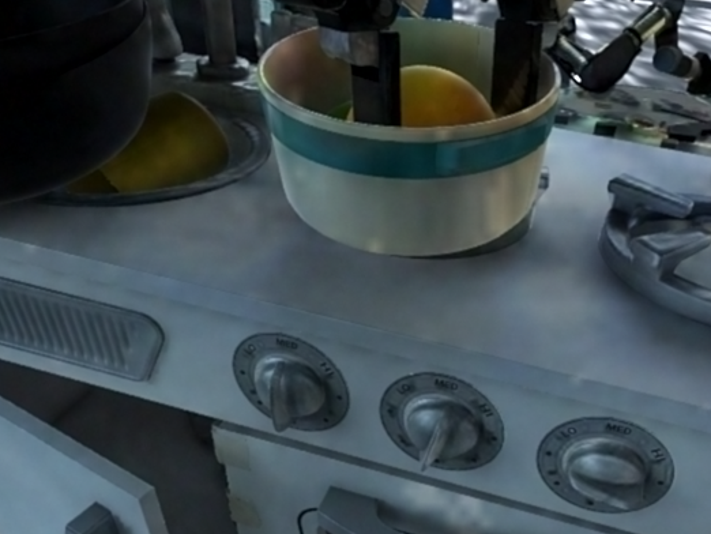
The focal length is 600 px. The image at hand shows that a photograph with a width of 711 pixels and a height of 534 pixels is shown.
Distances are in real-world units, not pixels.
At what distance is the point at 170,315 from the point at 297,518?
0.139 m

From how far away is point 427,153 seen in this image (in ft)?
0.709

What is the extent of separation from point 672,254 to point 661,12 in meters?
1.465

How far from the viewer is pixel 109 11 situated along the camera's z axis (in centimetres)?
29.3

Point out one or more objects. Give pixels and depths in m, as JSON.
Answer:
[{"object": "white pot", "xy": [427, 172], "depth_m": 0.221}, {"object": "sink basin", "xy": [252, 147], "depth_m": 0.406}]

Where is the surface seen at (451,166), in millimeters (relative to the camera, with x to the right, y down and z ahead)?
(35, -35, 216)

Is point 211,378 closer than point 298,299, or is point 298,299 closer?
point 298,299

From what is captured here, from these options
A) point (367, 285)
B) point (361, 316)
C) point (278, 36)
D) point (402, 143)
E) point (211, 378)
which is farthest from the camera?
point (278, 36)

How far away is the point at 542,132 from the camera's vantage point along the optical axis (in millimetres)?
225

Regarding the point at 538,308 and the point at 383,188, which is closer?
the point at 383,188

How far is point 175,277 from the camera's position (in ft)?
0.920

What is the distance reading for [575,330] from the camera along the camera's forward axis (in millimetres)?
248

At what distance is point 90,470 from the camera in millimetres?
308

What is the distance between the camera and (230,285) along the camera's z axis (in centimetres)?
27.5

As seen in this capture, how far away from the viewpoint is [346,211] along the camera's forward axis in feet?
0.796

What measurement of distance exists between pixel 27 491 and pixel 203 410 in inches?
5.39

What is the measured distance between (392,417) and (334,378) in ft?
0.107

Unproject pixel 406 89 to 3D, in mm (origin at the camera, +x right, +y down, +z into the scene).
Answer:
(20, -64, 229)
